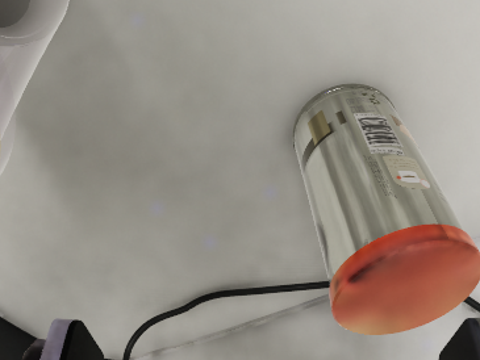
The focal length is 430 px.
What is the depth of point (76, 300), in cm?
39.9
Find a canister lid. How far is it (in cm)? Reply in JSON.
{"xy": [424, 284], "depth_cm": 18.6}
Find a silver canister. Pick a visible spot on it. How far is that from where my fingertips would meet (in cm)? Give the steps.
Where the fingertips would meet: pixel (270, 300), depth ≈ 10.5 cm
Silver canister: pixel (338, 153), depth ≈ 22.2 cm
Ahead = object depth - fingertip depth = 22.2 - 10.5 = 11.7 cm
Right of the fingertips ≈ 3.9 cm
Down from the fingertips ≈ -5.2 cm
Total distance = √(ahead² + right² + down²) = √(11.7² + 3.9² + (-5.2)²) = 13.4 cm
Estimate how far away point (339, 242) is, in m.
0.194
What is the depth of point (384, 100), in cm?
25.6
